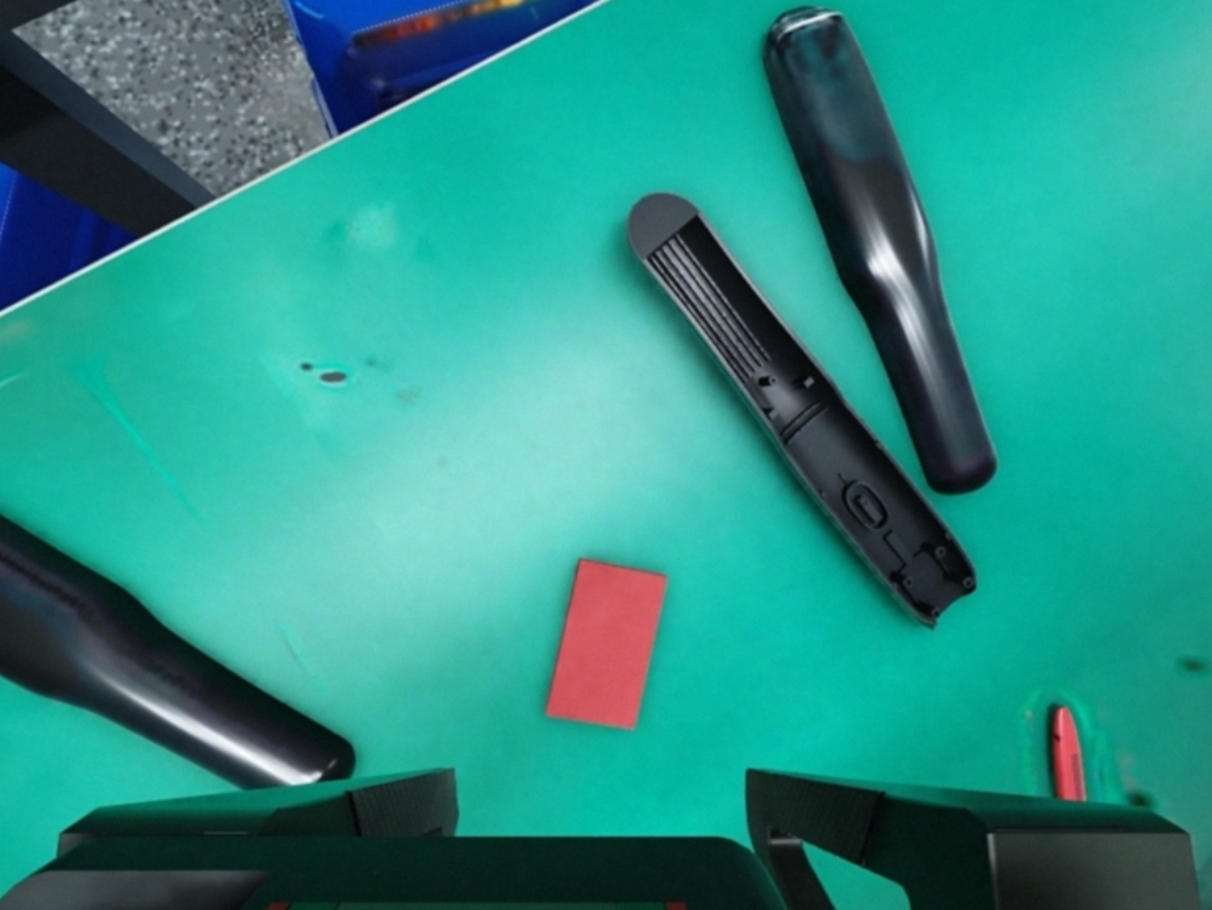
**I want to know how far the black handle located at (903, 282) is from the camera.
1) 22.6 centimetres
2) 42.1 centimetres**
1

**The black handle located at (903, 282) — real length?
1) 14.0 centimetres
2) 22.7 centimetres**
2

